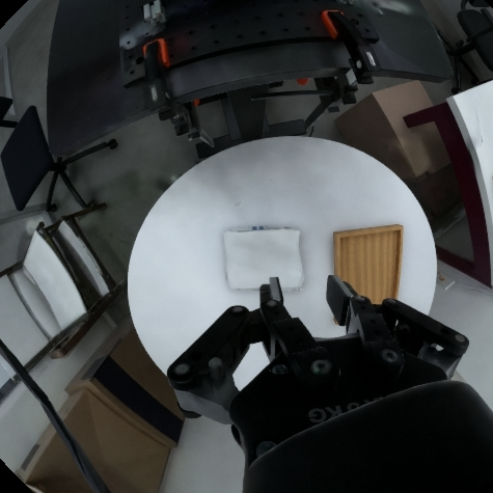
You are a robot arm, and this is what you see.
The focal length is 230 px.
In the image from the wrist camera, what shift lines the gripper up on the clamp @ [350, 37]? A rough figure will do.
right 6 centimetres, then up 24 centimetres

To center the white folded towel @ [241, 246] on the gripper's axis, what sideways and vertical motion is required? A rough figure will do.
left 6 centimetres, then down 6 centimetres

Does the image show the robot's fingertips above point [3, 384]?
yes

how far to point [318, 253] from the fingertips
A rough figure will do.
about 37 centimetres

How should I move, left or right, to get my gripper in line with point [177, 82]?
left

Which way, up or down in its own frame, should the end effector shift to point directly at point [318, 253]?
down

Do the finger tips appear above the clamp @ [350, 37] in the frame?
no

